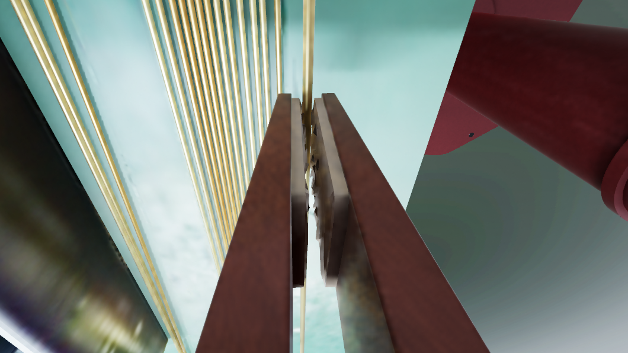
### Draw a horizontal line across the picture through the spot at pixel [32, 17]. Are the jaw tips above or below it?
below

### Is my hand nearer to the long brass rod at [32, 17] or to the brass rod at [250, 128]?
the brass rod

